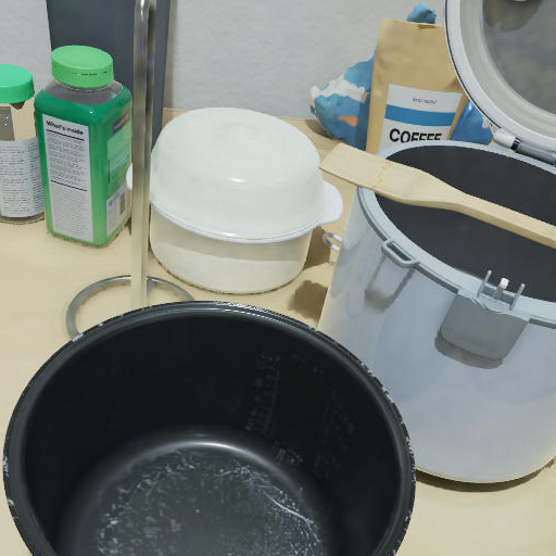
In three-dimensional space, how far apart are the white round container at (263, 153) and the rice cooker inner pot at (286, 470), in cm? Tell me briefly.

32.0cm

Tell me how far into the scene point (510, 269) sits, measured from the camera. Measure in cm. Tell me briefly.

Around 64.1cm.

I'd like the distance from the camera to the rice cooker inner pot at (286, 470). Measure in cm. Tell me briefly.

Somewhere near 50.4cm.

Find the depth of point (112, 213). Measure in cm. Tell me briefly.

70.2cm or so.

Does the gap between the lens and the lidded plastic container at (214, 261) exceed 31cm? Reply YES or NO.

YES

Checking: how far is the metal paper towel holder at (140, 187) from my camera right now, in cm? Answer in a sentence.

The depth is 51.6cm.

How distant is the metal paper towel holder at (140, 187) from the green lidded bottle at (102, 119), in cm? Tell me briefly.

Roughly 14.5cm.

